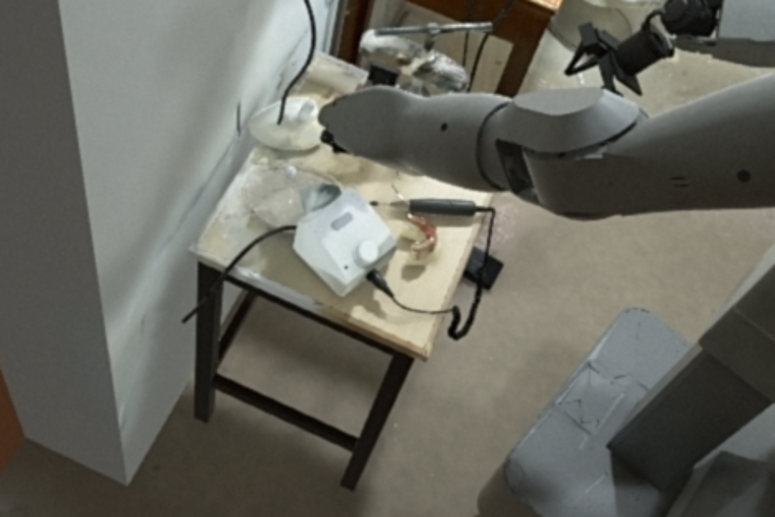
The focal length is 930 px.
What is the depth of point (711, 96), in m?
0.774
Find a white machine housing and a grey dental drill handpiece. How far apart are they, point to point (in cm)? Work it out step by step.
White machine housing: at (349, 237), depth ≈ 133.3 cm
Grey dental drill handpiece: at (440, 208), depth ≈ 145.7 cm
Difference across the image ≈ 14.1 cm
Depth difference = 145.7 - 133.3 = 12.4 cm
Distance = √(difference across the image² + depth difference²) = √(14.1² + 12.4²) = 18.8 cm
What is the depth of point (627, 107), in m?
0.840
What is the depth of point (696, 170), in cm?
75.4
